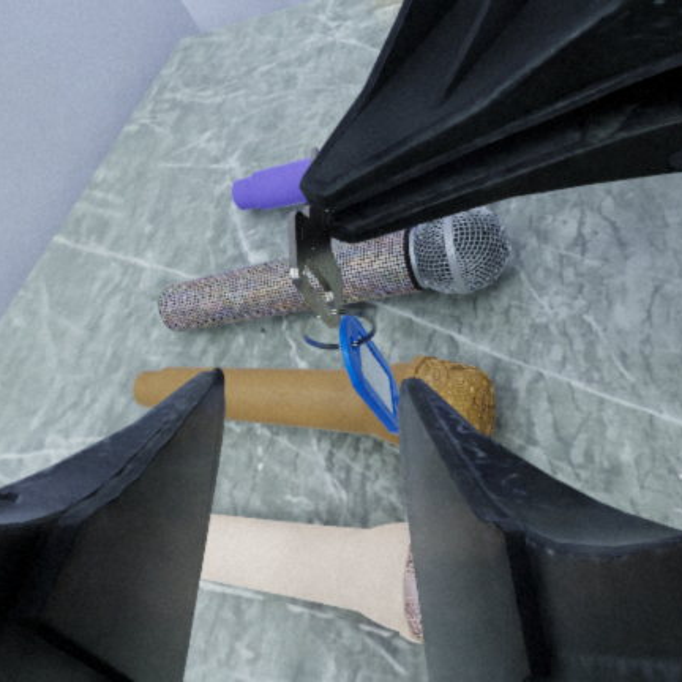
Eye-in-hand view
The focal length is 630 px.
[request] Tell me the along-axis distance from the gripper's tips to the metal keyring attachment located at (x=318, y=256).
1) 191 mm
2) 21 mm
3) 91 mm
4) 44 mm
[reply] 2)
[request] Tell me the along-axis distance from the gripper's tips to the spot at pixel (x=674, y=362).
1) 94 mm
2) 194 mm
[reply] 1)
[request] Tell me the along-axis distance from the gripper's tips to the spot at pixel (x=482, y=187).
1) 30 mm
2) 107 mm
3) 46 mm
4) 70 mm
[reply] 1)
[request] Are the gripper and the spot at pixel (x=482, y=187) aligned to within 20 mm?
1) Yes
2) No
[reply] 2)
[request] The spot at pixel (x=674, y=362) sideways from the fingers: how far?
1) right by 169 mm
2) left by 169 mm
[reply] 1)
